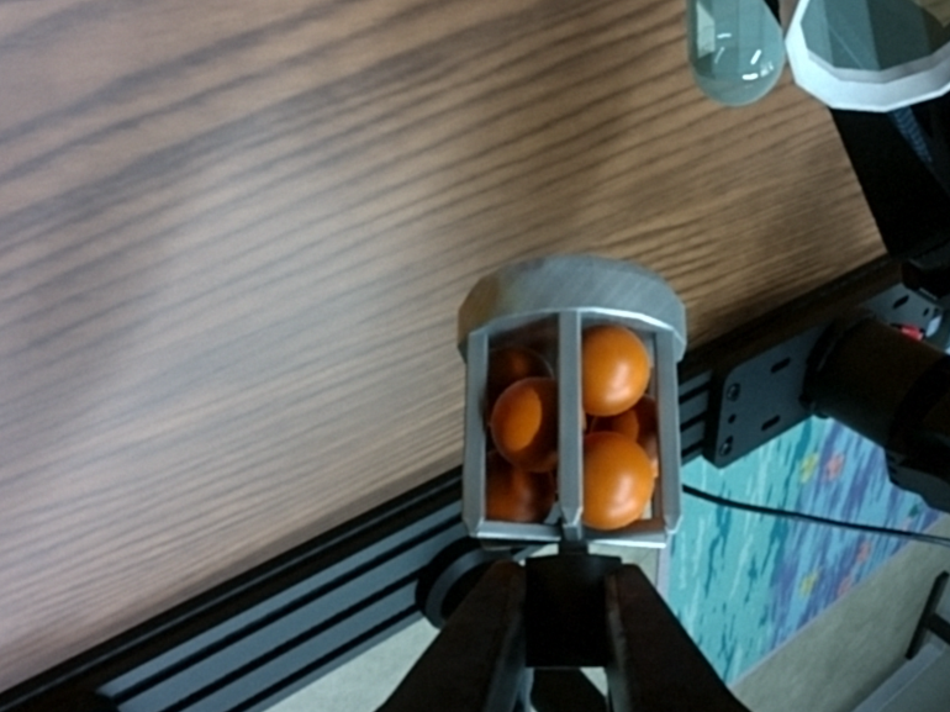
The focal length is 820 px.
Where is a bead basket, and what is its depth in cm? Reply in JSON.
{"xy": [566, 425], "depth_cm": 9.2}
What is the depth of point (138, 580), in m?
0.30
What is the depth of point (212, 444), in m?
0.29
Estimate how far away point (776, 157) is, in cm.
40.4
